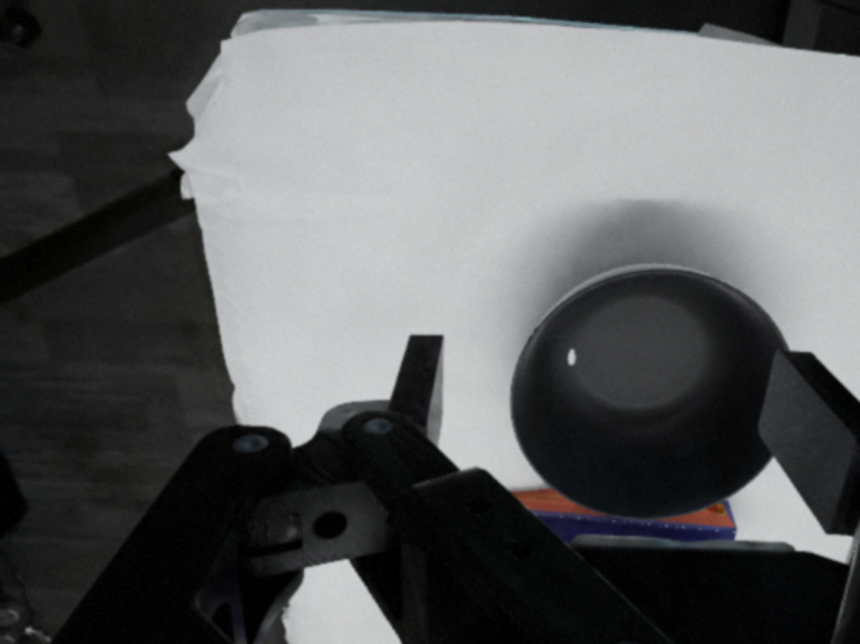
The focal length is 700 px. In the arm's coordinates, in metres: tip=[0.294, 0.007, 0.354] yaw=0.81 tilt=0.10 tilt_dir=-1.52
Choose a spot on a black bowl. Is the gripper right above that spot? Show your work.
Black bowl: at (661, 442)
Going straight down, the gripper lands at: (572, 132)
Error right in the image ≈ 0.085 m
Error up in the image ≈ -0.208 m
Image right, in the arm's axes = (cos(yaw), sin(yaw)) = (cos(0.81), sin(0.81)) = (0.689, 0.724)
Image up, in the arm's axes = (-sin(yaw), cos(yaw)) = (-0.724, 0.689)
Move = error right × image right + error up × image up = 0.085 × (0.689, 0.724) + (-0.208) × (-0.724, 0.689) = (0.209, -0.082) m
Goal = tip + move = (0.294, 0.007) + (0.209, -0.082) = (0.503, -0.075) m
Distance to move = √(0.209² + (-0.082)²) = 0.225 m
Lined up (within 0.02 m)? 0.225 ≥ 0.02, so no
